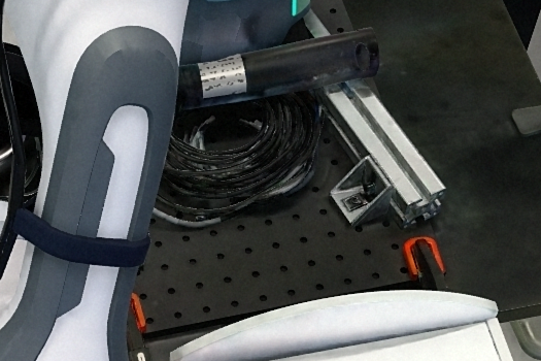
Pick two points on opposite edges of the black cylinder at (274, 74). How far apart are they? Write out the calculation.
Physical size ≈ 4.2 cm
Edge pixels: (269, 48), (279, 94)
Size in pixels = sqrt((279 - 269)^2 + (94 - 48)^2) = 47 px
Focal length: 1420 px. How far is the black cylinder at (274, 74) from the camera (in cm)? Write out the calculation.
Distance from the camera = focal length * physical size / size in pixels = 1420 * 4.2 / 47 = 126.9 cm
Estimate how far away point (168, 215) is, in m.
1.290
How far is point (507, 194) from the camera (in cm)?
129.6
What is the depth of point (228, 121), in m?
1.338
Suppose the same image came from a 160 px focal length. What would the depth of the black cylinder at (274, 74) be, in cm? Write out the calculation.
Distance from the camera = focal length * physical size / size in pixels = 160 * 4.2 / 47 = 14.3 cm
